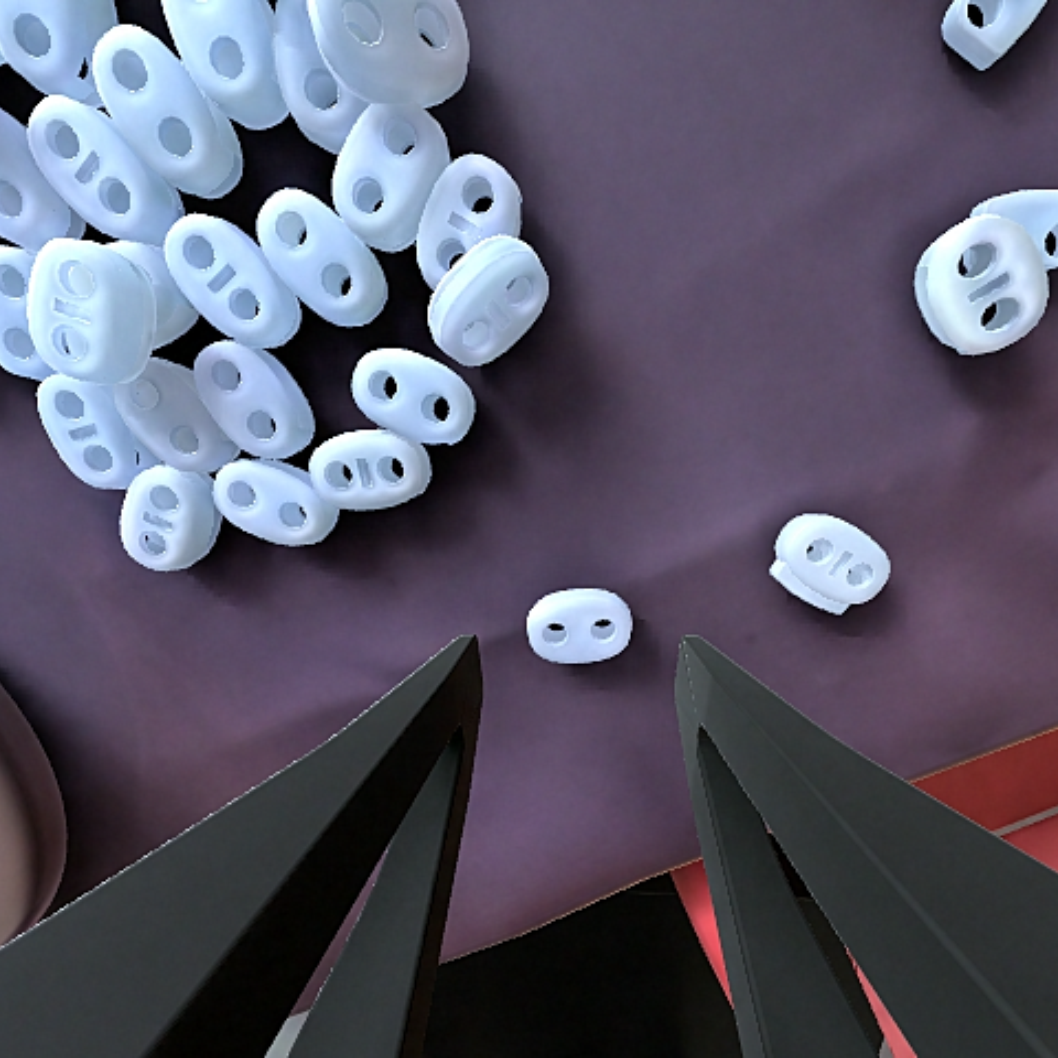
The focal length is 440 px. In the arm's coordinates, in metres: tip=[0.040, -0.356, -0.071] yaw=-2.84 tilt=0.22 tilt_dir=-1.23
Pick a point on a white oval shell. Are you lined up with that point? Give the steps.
White oval shell: at (554, 646)
Where the gripper would land: (578, 631)
Error right in the picture ≈ -0.004 m
Error up in the picture ≈ -0.004 m
Picture right, in the arm's axes = (cos(yaw), sin(yaw)) = (cos(-2.84), sin(-2.84)) = (-0.955, -0.297)
Picture up, in the arm's axes = (-sin(yaw), cos(yaw)) = (0.297, -0.955)
Move = error right × picture right + error up × picture up = -0.004 × (-0.955, -0.297) + (-0.004) × (0.297, -0.955) = (0.003, 0.005) m
Target = tip + move = (0.040, -0.356) + (0.003, 0.005) = (0.043, -0.351) m
Length of the move = √(0.003² + 0.005²) = 0.006 m
Lined up (within 0.02 m)? 0.006 < 0.02, so yes
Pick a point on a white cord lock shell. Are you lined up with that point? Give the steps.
White cord lock shell: at (243, 395)
Where the gripper would land: (578, 631)
Error right in the picture ≈ -0.062 m
Error up in the picture ≈ 0.047 m
Picture right, in the arm's axes = (cos(yaw), sin(yaw)) = (cos(-2.84), sin(-2.84)) = (-0.955, -0.297)
Picture up, in the arm's axes = (-sin(yaw), cos(yaw)) = (0.297, -0.955)
Move = error right × picture right + error up × picture up = -0.062 × (-0.955, -0.297) + 0.047 × (0.297, -0.955) = (0.073, -0.026) m
Target = tip + move = (0.040, -0.356) + (0.073, -0.026) = (0.113, -0.382) m
Length of the move = √(0.073² + (-0.026)²) = 0.077 m
Lined up (within 0.02 m)? 0.077 ≥ 0.02, so no
